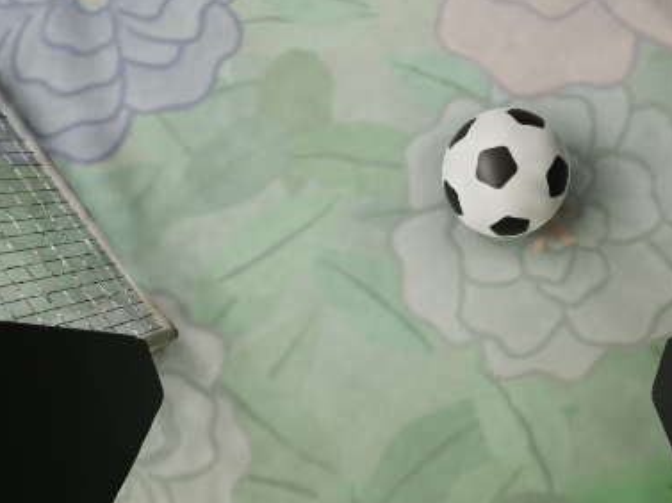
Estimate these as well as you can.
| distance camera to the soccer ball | 15.9 cm |
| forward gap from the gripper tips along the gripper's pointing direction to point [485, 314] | 8.1 cm |
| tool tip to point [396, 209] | 10.8 cm |
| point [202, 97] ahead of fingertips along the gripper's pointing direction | 12.8 cm |
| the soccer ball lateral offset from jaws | right by 2.7 cm |
